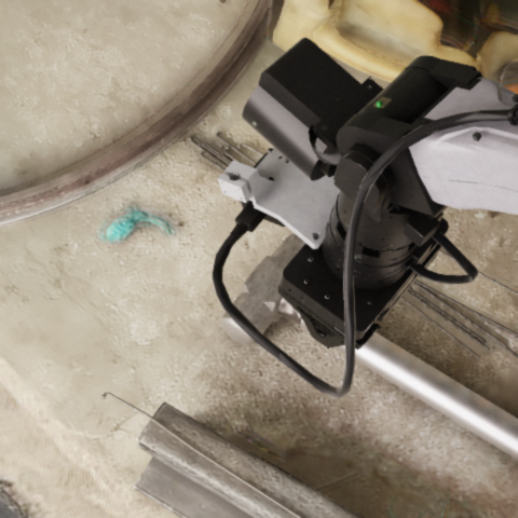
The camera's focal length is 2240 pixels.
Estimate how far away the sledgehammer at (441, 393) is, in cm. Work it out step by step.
Physical span ≈ 2.4 cm
Edge pixels: (433, 408), (452, 378)
Span in pixels = √((452 - 433)² + (408 - 378)²) = 36 px
Depth = focal length · physical span / span in pixels = 2240 · 2.4 / 36 = 149.3 cm
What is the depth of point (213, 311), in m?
1.575
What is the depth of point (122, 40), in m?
1.700
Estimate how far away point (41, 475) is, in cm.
159.2
